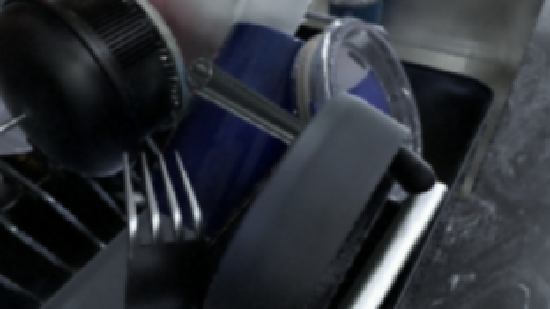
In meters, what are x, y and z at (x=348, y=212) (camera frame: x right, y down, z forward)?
(0.015, 0.013, 0.109)

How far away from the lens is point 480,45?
31.40 inches

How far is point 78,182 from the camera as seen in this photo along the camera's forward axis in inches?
14.76

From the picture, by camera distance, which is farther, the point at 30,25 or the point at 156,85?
the point at 156,85

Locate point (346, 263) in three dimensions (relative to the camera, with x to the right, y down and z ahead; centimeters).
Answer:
(2.3, 3.9, 17.4)

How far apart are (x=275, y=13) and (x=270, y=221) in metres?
0.191

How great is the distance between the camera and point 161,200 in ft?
0.684

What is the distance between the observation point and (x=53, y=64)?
0.563 ft

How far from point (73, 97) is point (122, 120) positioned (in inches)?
0.94

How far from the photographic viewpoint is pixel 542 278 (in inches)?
13.30

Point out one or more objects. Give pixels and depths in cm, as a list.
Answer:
- steel fork (164, 271): 13.4 cm
- dark grey round utensil (319, 172): 11.1 cm
- black round lid (71, 64): 17.2 cm

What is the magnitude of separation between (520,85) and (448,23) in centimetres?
34.6

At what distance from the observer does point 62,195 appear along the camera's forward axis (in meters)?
0.364

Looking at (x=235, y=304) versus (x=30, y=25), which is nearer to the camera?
(x=235, y=304)

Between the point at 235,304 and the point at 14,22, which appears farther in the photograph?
the point at 14,22

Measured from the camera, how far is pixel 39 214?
348 millimetres

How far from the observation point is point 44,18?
0.566 feet

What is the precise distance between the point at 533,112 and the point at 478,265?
0.195 metres
